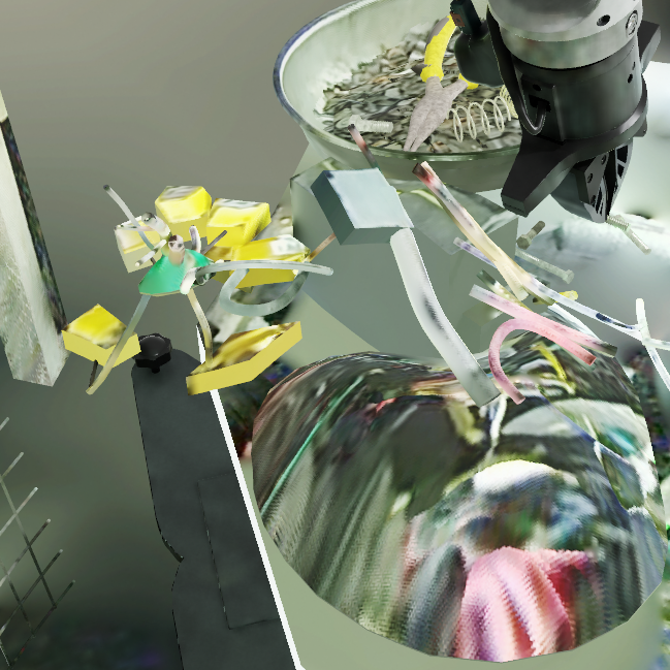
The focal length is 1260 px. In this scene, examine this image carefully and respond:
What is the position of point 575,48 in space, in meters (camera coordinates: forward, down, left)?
(0.634, -0.146, -0.122)

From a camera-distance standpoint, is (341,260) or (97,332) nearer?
(97,332)

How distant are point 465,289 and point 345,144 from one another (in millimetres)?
194

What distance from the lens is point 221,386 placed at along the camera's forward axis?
26.49 inches

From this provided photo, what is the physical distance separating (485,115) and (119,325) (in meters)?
0.305

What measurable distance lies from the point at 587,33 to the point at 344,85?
0.373m

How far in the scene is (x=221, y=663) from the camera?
61.77 inches

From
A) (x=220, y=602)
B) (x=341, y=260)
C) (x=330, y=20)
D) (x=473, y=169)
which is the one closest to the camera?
(x=341, y=260)

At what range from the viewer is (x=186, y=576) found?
5.483 feet

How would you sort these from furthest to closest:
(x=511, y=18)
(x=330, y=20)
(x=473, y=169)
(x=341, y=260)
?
(x=330, y=20), (x=473, y=169), (x=341, y=260), (x=511, y=18)

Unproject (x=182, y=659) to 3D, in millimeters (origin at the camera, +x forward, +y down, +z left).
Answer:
(1577, 402, 190)

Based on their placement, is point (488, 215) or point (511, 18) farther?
point (488, 215)

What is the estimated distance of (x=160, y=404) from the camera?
191.7 cm

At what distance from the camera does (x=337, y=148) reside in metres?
0.851

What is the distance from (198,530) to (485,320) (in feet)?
3.652

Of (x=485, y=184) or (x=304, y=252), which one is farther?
(x=485, y=184)

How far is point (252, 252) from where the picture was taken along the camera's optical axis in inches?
27.34

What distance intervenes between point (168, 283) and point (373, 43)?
0.442 meters

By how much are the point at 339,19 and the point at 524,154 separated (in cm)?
32.4

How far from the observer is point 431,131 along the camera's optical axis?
34.10 inches

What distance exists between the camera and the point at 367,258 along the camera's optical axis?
72.0 centimetres

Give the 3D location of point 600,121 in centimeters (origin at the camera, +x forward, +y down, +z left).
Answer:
(68.3, -11.7, -14.5)

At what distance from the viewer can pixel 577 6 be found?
0.619 meters
